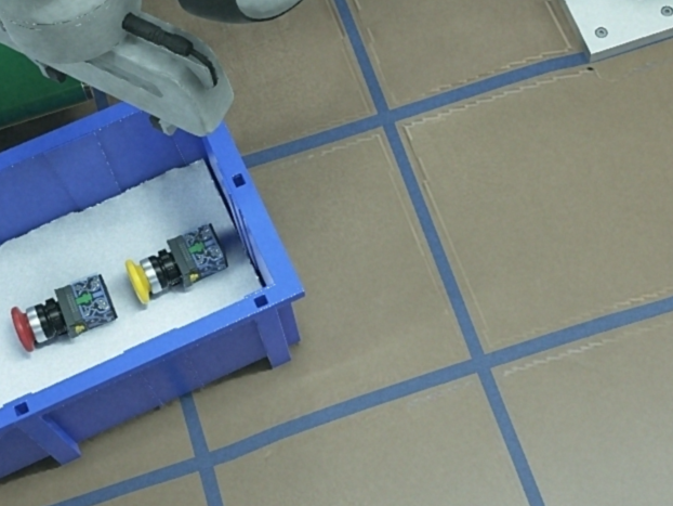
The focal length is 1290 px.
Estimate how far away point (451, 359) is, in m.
1.064
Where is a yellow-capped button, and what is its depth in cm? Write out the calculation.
Pixel: (194, 259)
Opposite edges: (132, 283), (221, 243)
Size in the image = sqrt((221 - 132)^2 + (283 - 243)^2) = 98 px
Real size: about 7.9 cm
Distance = focal length * real size / size in the image = 1290 * 7.9 / 98 = 104.0 cm
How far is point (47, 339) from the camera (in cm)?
104.4
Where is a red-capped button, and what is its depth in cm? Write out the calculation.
Pixel: (80, 316)
Opposite edges: (16, 331), (110, 295)
Size in the image = sqrt((110 - 16)^2 + (331 - 295)^2) = 101 px
Real size: about 7.8 cm
Distance = focal length * real size / size in the image = 1290 * 7.8 / 101 = 99.6 cm
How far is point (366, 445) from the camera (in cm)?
103.6
